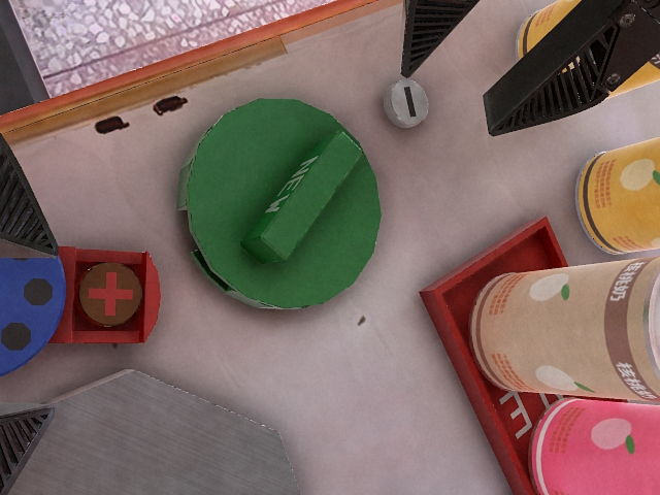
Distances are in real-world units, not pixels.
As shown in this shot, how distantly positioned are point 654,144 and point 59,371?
1.013ft

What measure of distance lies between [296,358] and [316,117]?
4.21 inches

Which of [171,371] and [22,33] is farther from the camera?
[22,33]

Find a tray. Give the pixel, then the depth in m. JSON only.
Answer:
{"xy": [503, 431], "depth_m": 0.365}

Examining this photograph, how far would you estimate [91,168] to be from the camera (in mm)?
297

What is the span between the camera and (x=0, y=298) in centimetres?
24.5

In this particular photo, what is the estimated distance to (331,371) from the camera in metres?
0.338

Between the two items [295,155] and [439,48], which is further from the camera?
[439,48]

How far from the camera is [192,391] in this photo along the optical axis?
306 millimetres

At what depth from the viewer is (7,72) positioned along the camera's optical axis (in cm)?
116.3

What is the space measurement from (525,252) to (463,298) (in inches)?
1.94

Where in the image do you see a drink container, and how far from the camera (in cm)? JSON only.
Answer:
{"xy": [559, 321], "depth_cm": 32.0}

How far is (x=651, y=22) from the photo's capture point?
0.883 ft

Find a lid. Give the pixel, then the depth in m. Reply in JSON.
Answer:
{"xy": [319, 201], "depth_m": 0.301}

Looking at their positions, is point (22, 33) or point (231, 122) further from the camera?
point (22, 33)

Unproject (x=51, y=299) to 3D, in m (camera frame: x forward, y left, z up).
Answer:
(0.253, 0.094, -0.018)

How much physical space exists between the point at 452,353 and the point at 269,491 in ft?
0.380

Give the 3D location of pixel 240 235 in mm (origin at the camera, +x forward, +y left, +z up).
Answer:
(307, 37, 5)

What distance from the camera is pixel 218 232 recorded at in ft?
0.991

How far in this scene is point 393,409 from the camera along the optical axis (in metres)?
0.351
